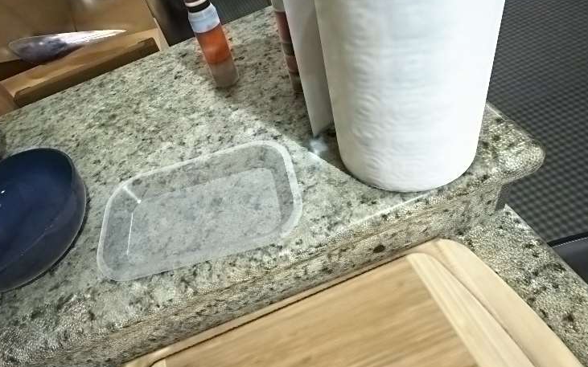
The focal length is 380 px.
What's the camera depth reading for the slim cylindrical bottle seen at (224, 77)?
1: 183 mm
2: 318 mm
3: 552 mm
3
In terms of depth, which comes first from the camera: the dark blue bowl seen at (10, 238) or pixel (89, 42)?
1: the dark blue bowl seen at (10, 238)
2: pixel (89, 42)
1
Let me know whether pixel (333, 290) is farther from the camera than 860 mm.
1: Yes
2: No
2
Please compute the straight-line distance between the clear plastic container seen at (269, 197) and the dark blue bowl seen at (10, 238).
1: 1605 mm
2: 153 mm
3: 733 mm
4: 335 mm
4
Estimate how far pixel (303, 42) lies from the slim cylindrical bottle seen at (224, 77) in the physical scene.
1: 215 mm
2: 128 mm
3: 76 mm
1
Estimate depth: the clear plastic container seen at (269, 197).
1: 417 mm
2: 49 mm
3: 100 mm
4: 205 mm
1
